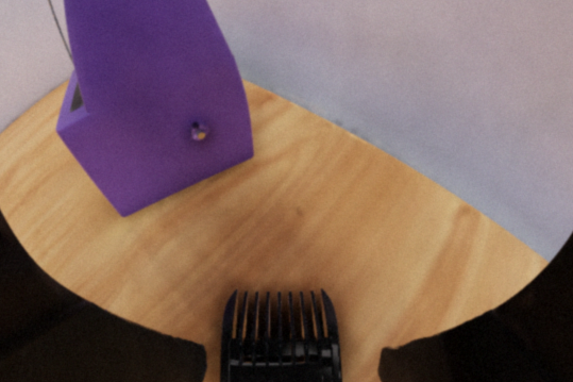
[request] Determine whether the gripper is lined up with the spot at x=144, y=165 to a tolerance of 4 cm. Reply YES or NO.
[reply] NO.
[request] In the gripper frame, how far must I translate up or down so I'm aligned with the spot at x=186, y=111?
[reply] Nudge it 9.0 cm up.
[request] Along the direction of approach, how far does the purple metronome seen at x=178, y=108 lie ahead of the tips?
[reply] Roughly 3.9 cm ahead of the tips.
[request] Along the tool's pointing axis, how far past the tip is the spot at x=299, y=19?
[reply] Around 12.1 cm forward.
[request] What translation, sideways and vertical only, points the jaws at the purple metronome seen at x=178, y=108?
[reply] Slide 5.5 cm left and 9.1 cm up.
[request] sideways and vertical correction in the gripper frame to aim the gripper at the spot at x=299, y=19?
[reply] It's 0.6 cm right and 19.2 cm up.
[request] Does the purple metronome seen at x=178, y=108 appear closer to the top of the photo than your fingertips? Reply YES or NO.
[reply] YES.
